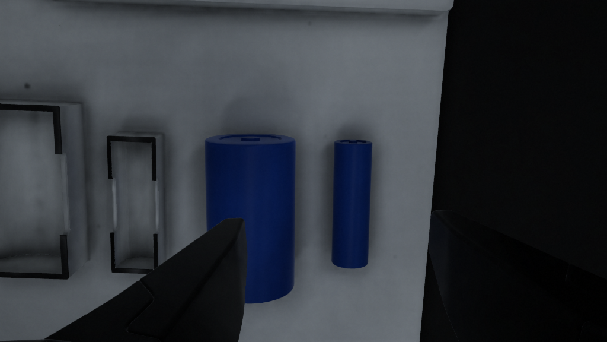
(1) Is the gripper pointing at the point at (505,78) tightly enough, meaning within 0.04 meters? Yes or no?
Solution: No.
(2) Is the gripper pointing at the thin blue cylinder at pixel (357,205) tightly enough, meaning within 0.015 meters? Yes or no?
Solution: No.
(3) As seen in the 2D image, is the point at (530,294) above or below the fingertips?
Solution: Below.
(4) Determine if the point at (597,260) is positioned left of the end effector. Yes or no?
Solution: No.
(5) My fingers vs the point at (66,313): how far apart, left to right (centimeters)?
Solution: 10.8 centimeters to the left.
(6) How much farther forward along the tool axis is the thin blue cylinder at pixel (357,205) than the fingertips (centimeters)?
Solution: About 7.3 centimeters.
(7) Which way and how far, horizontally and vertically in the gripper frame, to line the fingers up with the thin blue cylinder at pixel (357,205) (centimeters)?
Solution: 1.4 centimeters to the right and 2.8 centimeters down.
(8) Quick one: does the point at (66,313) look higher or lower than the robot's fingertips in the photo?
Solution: Lower.
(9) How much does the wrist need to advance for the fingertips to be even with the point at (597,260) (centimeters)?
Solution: About 8.8 centimeters.
